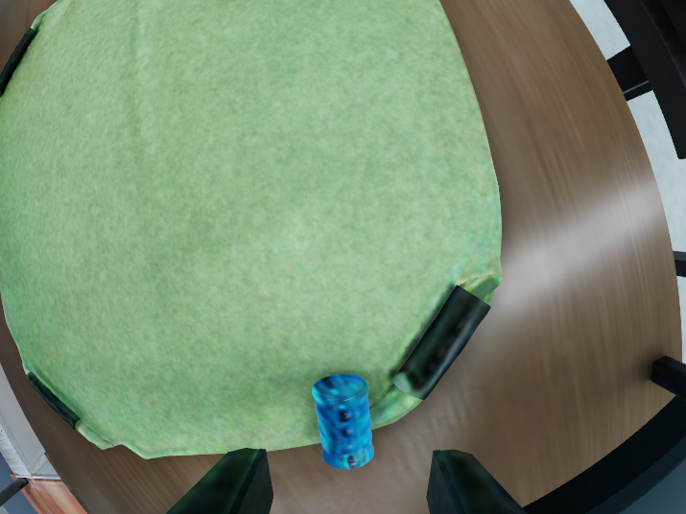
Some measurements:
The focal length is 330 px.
Question: The blue cylinder closer than 10 mm to the fingertips? Reply YES or NO.
Answer: NO

Question: Is the arm lined up on the point at (453, 211), give or take 50 mm? Reply YES or NO.
Answer: NO

Question: Along the approach axis only, how far from the fingertips to the point at (314, 179)?
Answer: ~47 mm

